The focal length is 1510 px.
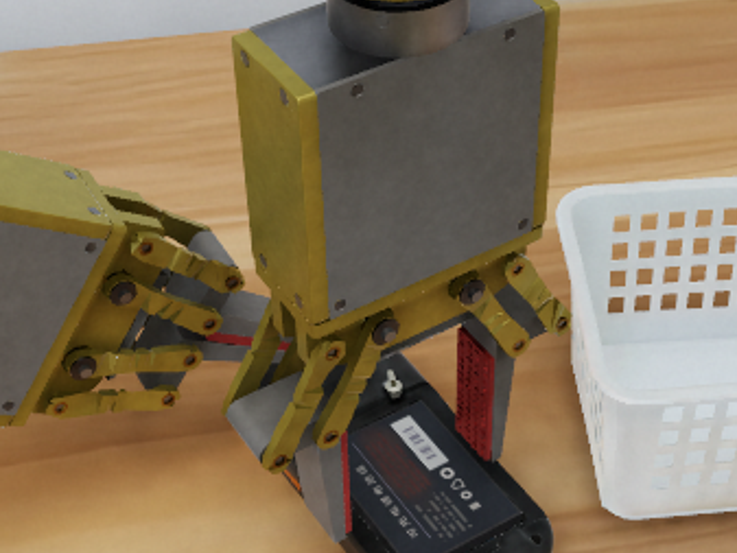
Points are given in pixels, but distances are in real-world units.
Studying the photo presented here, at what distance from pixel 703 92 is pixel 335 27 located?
450 millimetres

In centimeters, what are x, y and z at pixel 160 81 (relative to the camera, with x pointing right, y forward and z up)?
(-11.6, 85.2, 10.9)

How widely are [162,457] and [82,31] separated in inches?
12.81

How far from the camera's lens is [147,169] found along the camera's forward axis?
793 mm

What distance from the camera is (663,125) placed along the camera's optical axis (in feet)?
2.680

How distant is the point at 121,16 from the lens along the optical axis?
0.873m

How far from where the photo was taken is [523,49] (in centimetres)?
45.3

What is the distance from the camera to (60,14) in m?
0.866

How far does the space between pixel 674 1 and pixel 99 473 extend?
1.559 ft

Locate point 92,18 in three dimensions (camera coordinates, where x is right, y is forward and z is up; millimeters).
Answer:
(-157, 871, 148)

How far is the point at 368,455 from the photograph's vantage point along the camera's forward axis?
0.620 metres

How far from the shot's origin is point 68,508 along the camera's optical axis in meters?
0.628

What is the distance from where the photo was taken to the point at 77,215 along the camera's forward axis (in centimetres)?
52.5

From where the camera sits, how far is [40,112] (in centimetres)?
83.2

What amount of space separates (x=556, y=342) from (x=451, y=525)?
0.133 metres

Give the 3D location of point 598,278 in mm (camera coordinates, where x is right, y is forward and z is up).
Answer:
(101, 662, -1)

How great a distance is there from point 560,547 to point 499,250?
6.31 inches
